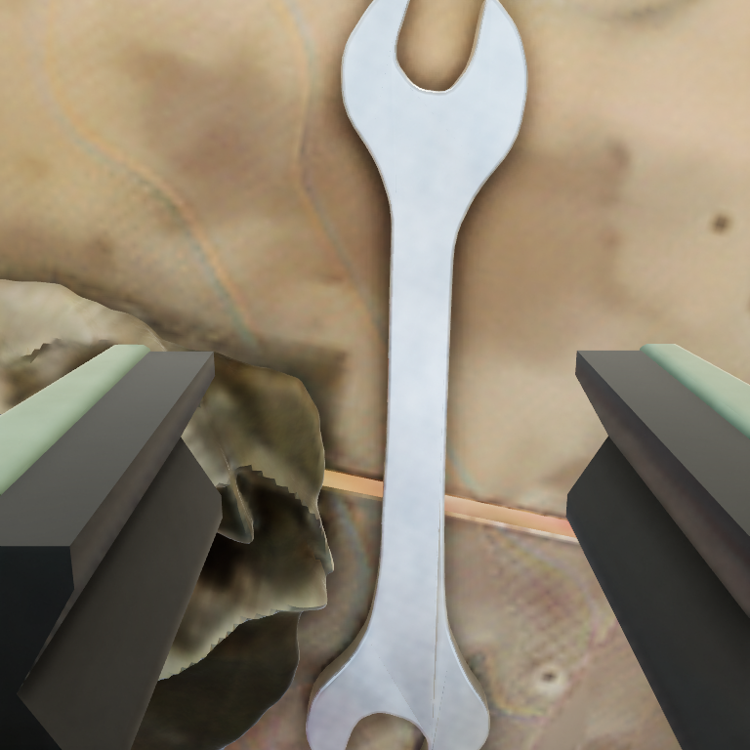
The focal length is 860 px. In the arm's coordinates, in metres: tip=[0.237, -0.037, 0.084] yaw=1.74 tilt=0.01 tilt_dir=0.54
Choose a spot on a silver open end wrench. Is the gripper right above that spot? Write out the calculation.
Silver open end wrench: at (394, 645)
Where the gripper would land: (387, 328)
Gap right in the picture ≈ 0.001 m
Gap up in the picture ≈ -0.063 m
Picture right, in the arm's axes = (cos(yaw), sin(yaw)) = (cos(1.74), sin(1.74)) = (-0.168, 0.986)
Picture up, in the arm's axes = (-sin(yaw), cos(yaw)) = (-0.986, -0.168)
Move = gap right * picture right + gap up * picture up = 0.001 * (-0.168, 0.986) + (-0.063) * (-0.986, -0.168) = (0.062, 0.012) m
Target = tip + move = (0.237, -0.037) + (0.062, 0.012) = (0.299, -0.025) m
Distance to move = sqrt(0.062^2 + 0.012^2) = 0.063 m
Lined up (within 0.02 m)? 0.063 >= 0.02, so no
